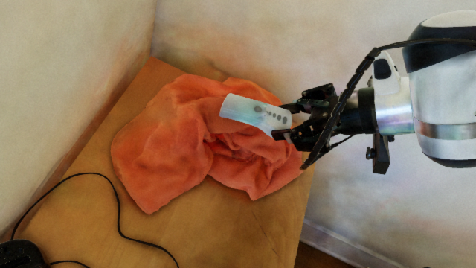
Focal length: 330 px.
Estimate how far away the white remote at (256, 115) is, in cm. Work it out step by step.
Physical size ≈ 4.6 cm
Opposite edges: (253, 125), (261, 102)
Apparent size = √((261 − 253)² + (125 − 102)²) = 24 px
Depth = focal length × physical size / apparent size = 330 × 4.6 / 24 = 63.2 cm
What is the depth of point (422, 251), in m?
1.30
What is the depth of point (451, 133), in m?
0.37
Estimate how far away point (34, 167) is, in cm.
54.8
